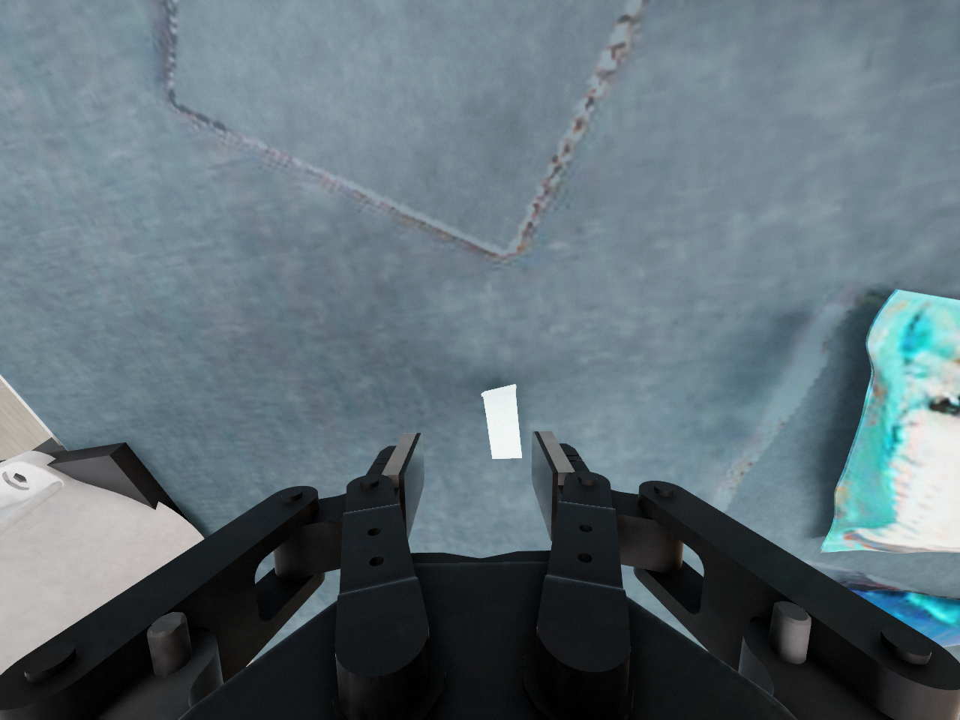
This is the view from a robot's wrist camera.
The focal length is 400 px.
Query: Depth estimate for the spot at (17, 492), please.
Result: about 26.4 cm
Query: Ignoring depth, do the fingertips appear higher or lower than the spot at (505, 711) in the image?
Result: higher
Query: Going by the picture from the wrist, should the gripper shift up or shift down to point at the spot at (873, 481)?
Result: down
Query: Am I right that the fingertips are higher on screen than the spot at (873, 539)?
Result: yes
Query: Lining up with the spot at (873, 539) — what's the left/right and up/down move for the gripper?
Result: right 24.3 cm, down 8.9 cm
